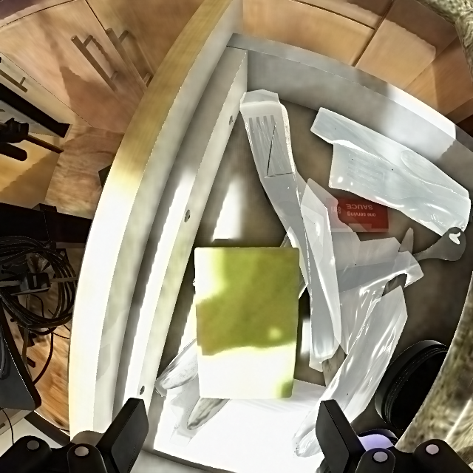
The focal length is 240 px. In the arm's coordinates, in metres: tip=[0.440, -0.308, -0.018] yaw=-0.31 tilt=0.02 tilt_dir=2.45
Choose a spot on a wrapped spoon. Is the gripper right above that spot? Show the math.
Wrapped spoon: at (381, 344)
Spot straight below the gripper: (235, 361)
Gap right in the image ≈ 0.125 m
Gap up in the image ≈ -0.006 m, ignoring height (the point only appears above the landing spot because of the viewpoint)
Image right, in the arm's axes = (cos(yaw), sin(yaw)) = (cos(-0.31), sin(-0.31)) = (0.952, -0.305)
Image up, in the arm's axes = (-sin(yaw), cos(yaw)) = (0.305, 0.952)
Move = gap right × image right + gap up × image up = 0.125 × (0.952, -0.305) + (-0.006) × (0.305, 0.952) = (0.117, -0.044) m
New position = tip + move = (0.440, -0.308) + (0.117, -0.044) = (0.557, -0.352) m
Distance to move = √(0.117² + (-0.044)²) = 0.125 m
Lined up (within 0.02 m)? 0.125 ≥ 0.02, so no
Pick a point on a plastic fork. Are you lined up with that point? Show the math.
Plastic fork: at (307, 229)
Spot straight below the gripper: (235, 361)
Gap right in the image ≈ 0.048 m
Gap up in the image ≈ 0.091 m
Image right, in the arm's axes = (cos(yaw), sin(yaw)) = (cos(-0.31), sin(-0.31)) = (0.952, -0.305)
Image up, in the arm's axes = (-sin(yaw), cos(yaw)) = (0.305, 0.952)
Move = gap right × image right + gap up × image up = 0.048 × (0.952, -0.305) + 0.091 × (0.305, 0.952) = (0.073, 0.072) m
New position = tip + move = (0.440, -0.308) + (0.073, 0.072) = (0.513, -0.236) m
Distance to move = √(0.073² + 0.072²) = 0.103 m
Lined up (within 0.02 m)? 0.103 ≥ 0.02, so no
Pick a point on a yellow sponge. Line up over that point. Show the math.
Yellow sponge: at (247, 352)
Spot straight below the gripper: (235, 361)
Gap right in the image ≈ 0.009 m
Gap up in the image ≈ 0.007 m
Image right, in the arm's axes = (cos(yaw), sin(yaw)) = (cos(-0.31), sin(-0.31)) = (0.952, -0.305)
Image up, in the arm's axes = (-sin(yaw), cos(yaw)) = (0.305, 0.952)
Move = gap right × image right + gap up × image up = 0.009 × (0.952, -0.305) + 0.007 × (0.305, 0.952) = (0.011, 0.004) m
New position = tip + move = (0.440, -0.308) + (0.011, 0.004) = (0.451, -0.304) m
Distance to move = √(0.011² + 0.004²) = 0.012 m
Lined up to begin with (within 0.02 m)? 0.012 < 0.02, so yes
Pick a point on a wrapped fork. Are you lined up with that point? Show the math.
Wrapped fork: at (448, 204)
Spot straight below the gripper: (235, 361)
Gap right in the image ≈ 0.194 m
Gap up in the image ≈ 0.116 m
Image right, in the arm's axes = (cos(yaw), sin(yaw)) = (cos(-0.31), sin(-0.31)) = (0.952, -0.305)
Image up, in the arm's axes = (-sin(yaw), cos(yaw)) = (0.305, 0.952)
Move = gap right × image right + gap up × image up = 0.194 × (0.952, -0.305) + 0.116 × (0.305, 0.952) = (0.220, 0.051) m
New position = tip + move = (0.440, -0.308) + (0.220, 0.051) = (0.660, -0.257) m
Distance to move = √(0.220² + 0.051²) = 0.226 m
Lined up (within 0.02 m)? 0.226 ≥ 0.02, so no
